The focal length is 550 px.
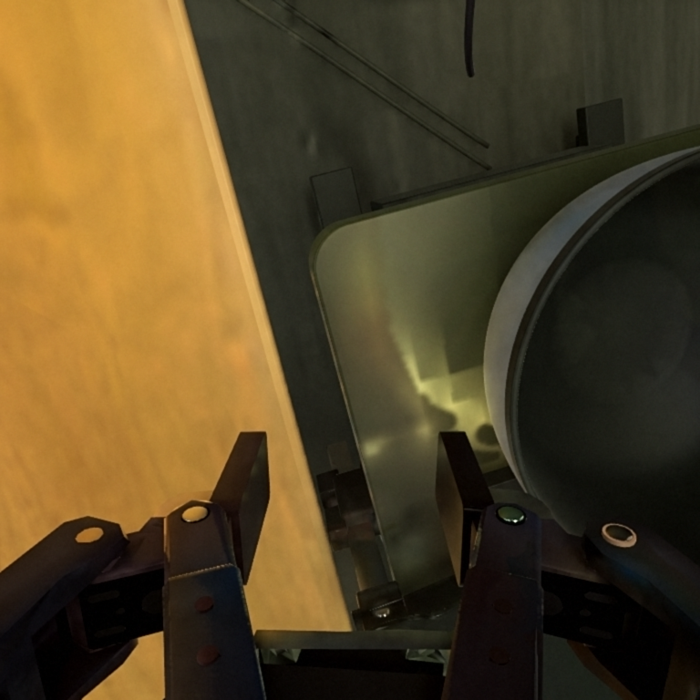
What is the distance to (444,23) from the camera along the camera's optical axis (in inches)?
36.59

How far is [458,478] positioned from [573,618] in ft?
0.12

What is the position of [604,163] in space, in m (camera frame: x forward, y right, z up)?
(0.259, 0.120, 0.087)

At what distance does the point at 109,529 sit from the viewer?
10.4 cm

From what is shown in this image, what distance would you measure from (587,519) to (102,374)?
9.46 inches

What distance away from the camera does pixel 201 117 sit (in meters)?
0.24

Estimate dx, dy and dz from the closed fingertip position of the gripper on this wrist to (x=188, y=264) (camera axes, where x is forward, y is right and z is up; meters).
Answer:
(0.102, -0.077, 0.071)

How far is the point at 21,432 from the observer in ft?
0.88

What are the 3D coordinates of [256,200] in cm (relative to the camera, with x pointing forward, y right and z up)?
(96.2, -16.3, 26.2)

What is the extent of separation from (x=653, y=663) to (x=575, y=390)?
0.20 metres

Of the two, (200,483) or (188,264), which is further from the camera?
(200,483)

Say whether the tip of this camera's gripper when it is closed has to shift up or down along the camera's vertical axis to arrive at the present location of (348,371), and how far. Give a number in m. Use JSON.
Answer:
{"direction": "up", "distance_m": 0.021}

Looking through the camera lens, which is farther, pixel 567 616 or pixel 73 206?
pixel 73 206

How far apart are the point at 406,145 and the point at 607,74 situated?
394mm

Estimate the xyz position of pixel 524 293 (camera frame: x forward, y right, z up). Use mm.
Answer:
(203, 64, 21)

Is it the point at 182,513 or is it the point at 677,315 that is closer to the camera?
the point at 182,513

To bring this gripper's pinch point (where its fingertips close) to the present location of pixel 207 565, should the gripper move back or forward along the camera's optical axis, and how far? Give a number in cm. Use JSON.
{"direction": "back", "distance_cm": 6.3}

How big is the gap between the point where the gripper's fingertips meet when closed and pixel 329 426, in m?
0.97

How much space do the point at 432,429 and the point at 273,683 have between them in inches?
8.50

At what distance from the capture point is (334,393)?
3.613ft

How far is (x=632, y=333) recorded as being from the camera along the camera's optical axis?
28.4 centimetres

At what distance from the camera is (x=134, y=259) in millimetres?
254

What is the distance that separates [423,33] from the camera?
92.8cm

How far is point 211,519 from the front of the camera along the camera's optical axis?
10.6cm

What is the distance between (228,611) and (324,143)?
0.96m

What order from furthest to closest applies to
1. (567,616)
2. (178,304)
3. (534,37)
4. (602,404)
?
(534,37)
(602,404)
(178,304)
(567,616)

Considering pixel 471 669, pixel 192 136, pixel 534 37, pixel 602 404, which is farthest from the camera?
pixel 534 37
